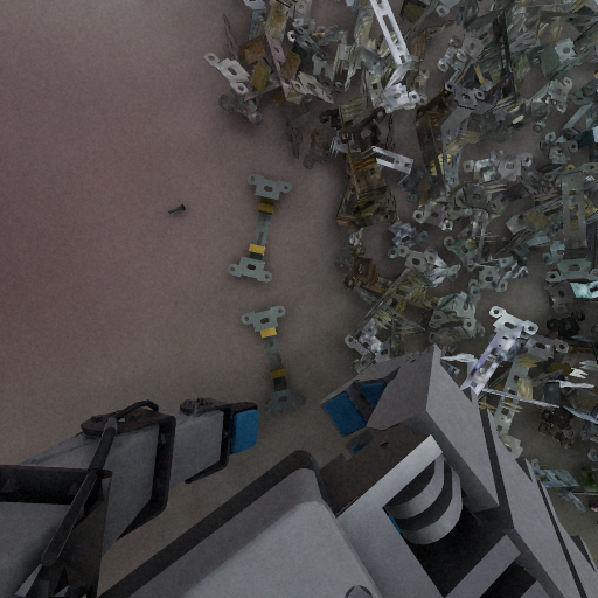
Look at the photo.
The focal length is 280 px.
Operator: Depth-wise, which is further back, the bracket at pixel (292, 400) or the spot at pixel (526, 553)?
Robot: bracket at pixel (292, 400)
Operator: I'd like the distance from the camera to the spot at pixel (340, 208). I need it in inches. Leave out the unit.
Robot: 8.9
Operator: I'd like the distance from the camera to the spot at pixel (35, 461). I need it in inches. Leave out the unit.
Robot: 3.4
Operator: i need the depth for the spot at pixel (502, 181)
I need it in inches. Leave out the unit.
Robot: 8.3
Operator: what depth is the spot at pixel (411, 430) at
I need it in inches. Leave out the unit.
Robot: 2.9
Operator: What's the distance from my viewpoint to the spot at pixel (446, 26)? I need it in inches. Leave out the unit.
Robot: 8.7
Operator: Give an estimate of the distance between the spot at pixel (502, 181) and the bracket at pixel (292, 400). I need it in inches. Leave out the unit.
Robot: 9.1
